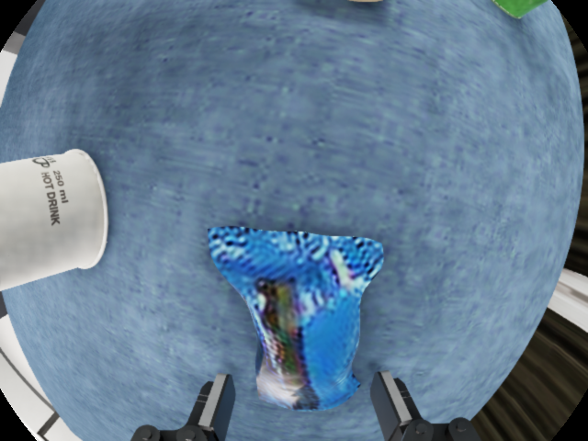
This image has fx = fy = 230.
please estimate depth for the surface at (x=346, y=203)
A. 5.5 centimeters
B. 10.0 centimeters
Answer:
B
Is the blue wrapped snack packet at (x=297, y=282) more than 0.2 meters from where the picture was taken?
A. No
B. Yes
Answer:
A
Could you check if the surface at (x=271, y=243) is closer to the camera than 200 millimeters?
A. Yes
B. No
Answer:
A
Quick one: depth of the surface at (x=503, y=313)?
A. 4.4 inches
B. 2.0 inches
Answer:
A
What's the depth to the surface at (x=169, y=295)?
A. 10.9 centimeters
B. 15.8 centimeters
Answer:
A
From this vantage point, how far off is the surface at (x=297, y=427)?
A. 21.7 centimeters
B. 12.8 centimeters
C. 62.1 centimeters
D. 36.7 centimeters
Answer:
B
